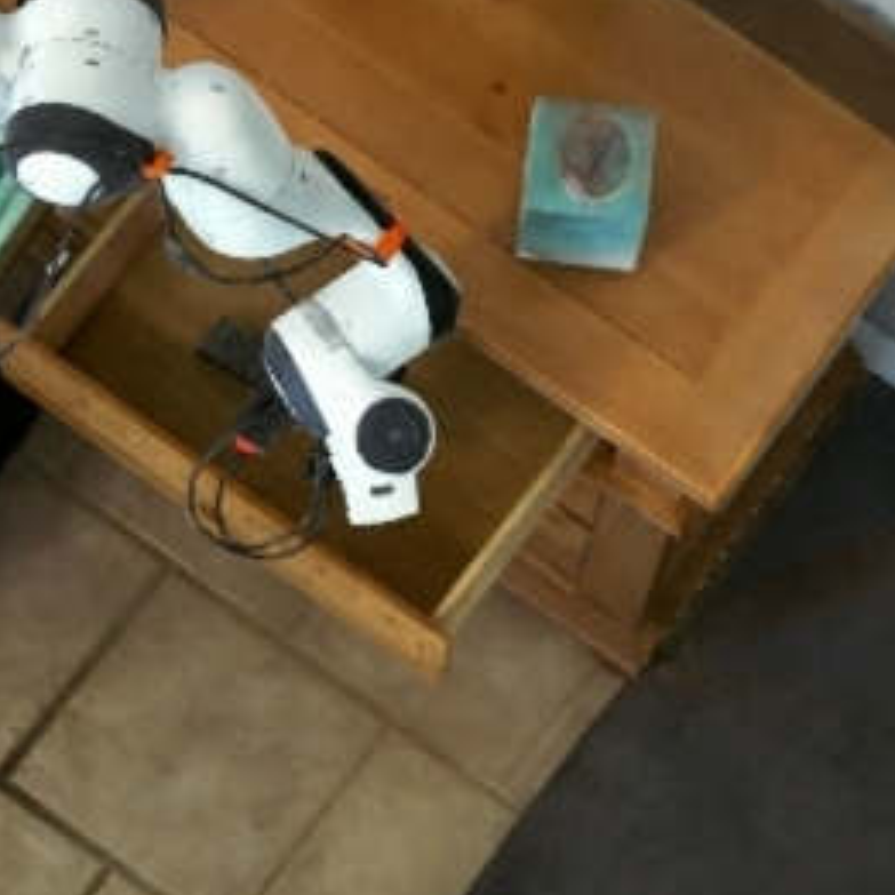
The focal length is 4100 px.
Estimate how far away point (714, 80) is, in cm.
394.7
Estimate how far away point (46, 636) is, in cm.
457.2
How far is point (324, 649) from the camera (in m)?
4.610
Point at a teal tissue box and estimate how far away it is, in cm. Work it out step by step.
Pixel: (581, 166)
Endpoints: (525, 176), (651, 190)
Apparent span = sqrt((651 - 525)**2 + (190 - 176)**2) = 127 px
Real span ~ 11.6 cm
Depth = focal length * real span / apparent span = 4100 * 11.6 / 127 = 374.5 cm
